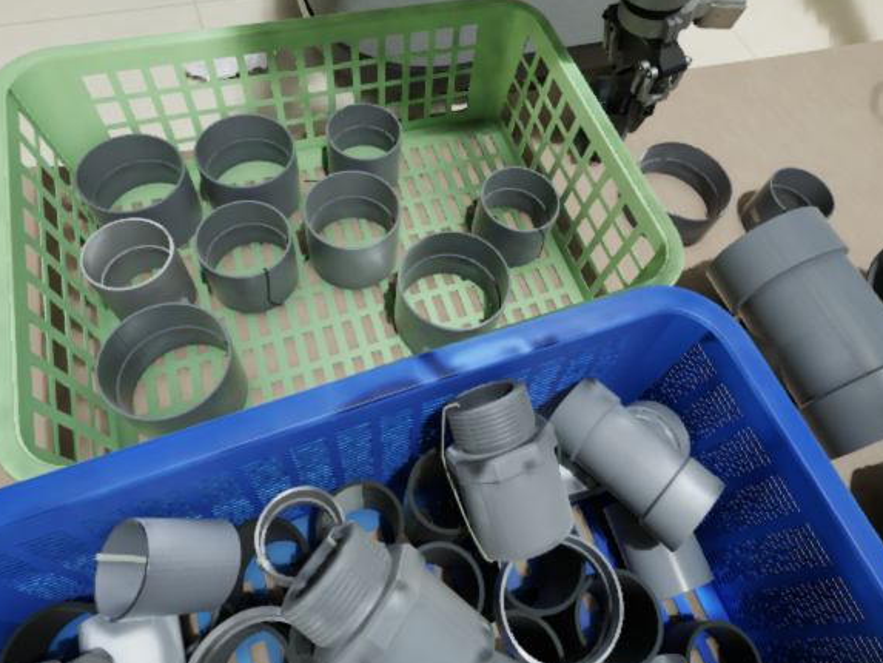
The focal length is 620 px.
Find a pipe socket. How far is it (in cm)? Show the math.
Position in the image: (544, 199)
Endpoints: (479, 200), (549, 230)
Size in the image = √((549 − 479)² + (230 − 200)²) = 76 px
Physical size ≈ 6.9 cm
Distance = focal length × physical size / size in the image = 620 × 6.9 / 76 = 56.3 cm
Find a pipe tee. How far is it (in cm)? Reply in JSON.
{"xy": [658, 475], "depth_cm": 39.8}
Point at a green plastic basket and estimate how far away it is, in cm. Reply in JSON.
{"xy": [28, 85], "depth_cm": 47.2}
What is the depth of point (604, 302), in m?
0.409
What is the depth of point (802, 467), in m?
0.375
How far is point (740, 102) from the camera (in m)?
0.789
